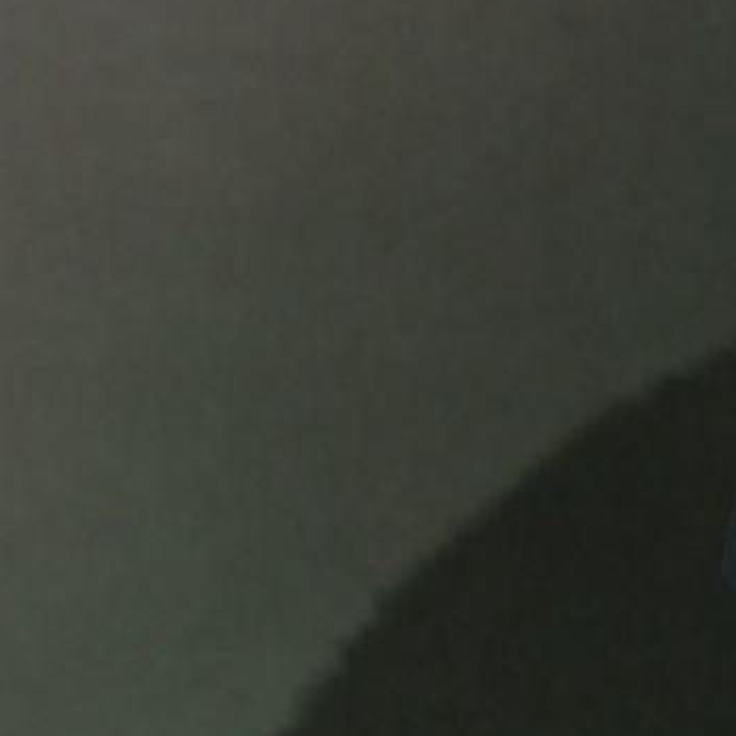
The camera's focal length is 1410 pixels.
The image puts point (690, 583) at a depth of 56.7 centimetres.
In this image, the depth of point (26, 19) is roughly 66.5 centimetres.
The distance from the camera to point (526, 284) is 62.8 centimetres.
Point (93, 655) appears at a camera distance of 51.4 centimetres.
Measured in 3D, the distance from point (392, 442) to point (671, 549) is 11.8 centimetres.
